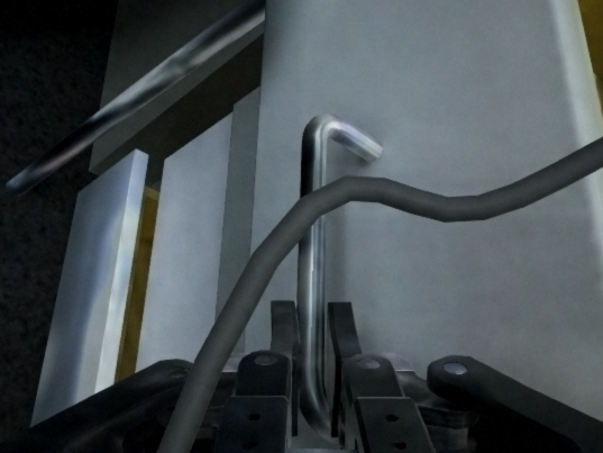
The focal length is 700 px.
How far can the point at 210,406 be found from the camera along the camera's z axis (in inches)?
5.69

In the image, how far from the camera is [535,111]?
20.3 cm

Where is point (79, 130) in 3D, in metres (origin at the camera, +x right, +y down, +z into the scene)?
(-0.272, -0.117, 0.849)

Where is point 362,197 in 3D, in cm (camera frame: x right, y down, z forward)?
(0.9, -0.4, 10.5)

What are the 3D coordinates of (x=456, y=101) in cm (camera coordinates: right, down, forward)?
(5.1, -4.1, 22.8)

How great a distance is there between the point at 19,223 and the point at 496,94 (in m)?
0.88

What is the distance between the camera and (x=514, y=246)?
0.19 metres

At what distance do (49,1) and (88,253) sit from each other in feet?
1.76

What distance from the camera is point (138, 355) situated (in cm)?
72.3

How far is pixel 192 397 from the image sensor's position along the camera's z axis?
0.09m

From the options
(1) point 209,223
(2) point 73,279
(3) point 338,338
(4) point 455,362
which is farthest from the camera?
(2) point 73,279

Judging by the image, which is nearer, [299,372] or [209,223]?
[299,372]

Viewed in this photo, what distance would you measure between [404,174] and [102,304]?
1.880 ft

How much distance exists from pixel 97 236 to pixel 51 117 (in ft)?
1.10

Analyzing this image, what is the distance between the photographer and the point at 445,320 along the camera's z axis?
7.89 inches

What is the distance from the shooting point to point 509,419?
0.435 ft

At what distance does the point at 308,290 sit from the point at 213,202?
1.745 feet

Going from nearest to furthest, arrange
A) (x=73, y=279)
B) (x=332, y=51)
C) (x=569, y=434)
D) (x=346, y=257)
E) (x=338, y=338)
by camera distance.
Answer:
(x=569, y=434)
(x=338, y=338)
(x=346, y=257)
(x=332, y=51)
(x=73, y=279)

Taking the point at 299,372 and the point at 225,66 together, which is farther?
the point at 225,66

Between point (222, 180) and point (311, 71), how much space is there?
431 millimetres

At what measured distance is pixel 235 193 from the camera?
680 mm

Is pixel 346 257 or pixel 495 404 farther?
pixel 346 257

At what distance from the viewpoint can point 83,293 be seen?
0.79m
